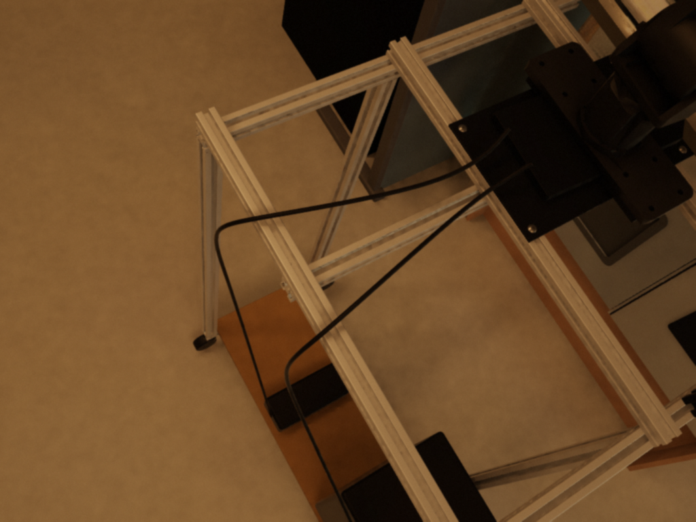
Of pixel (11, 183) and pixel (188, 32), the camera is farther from pixel (188, 32).
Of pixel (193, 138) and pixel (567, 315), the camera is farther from pixel (193, 138).
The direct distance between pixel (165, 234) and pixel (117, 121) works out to 1 ft.
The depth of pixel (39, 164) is 5 ft.
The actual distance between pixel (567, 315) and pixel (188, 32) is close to 4 ft.
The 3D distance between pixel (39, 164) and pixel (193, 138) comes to 1 ft.
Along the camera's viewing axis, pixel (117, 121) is 5 ft out.
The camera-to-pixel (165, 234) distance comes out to 5 ft.
